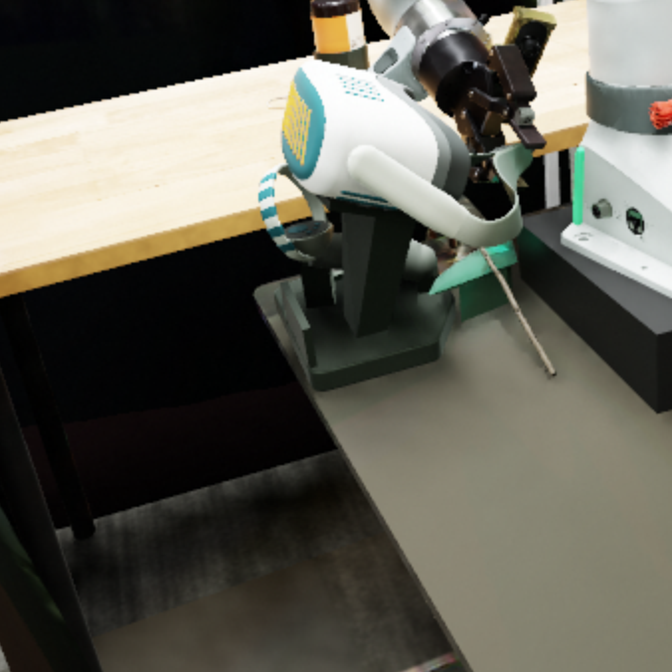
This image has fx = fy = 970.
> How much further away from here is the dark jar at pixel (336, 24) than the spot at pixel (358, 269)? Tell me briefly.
I'd say 20.5 inches.
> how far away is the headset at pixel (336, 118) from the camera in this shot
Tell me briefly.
27.7 inches from the camera.
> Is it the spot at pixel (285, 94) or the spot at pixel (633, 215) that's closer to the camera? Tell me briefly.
The spot at pixel (633, 215), I think.
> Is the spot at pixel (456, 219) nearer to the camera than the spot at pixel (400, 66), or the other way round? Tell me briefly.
The spot at pixel (456, 219), it seems.
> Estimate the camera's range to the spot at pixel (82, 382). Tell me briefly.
It's roughly 82.9 inches from the lens.
